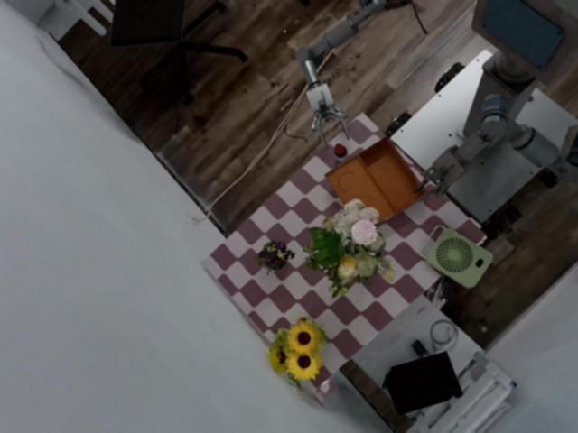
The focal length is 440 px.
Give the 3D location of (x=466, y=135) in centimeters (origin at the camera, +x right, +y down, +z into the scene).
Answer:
(77.8, -35.4, 193.3)

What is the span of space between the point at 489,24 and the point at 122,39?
6.160 ft

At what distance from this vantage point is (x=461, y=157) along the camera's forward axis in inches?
48.16

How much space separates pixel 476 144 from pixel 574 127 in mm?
321

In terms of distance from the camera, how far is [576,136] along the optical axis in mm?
1244

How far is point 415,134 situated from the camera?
2.006 metres

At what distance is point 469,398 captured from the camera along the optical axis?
1439 millimetres

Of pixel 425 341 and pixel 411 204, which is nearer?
pixel 411 204

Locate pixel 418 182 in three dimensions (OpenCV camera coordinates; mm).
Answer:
(439, -115, 1496)

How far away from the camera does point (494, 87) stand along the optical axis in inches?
56.79

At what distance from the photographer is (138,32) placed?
231.0 centimetres

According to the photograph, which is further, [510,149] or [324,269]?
[510,149]

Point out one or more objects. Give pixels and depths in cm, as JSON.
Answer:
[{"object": "black box", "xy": [417, 382], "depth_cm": 166.0}, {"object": "green portable fan", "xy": [462, 258], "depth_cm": 142.1}, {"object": "office chair", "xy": [152, 16], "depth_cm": 230.7}]

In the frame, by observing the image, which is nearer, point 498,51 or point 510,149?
point 498,51

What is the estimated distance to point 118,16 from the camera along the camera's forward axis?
2363mm

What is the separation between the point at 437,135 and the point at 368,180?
653 millimetres

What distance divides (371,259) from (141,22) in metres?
1.873

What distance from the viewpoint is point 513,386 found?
4.167ft
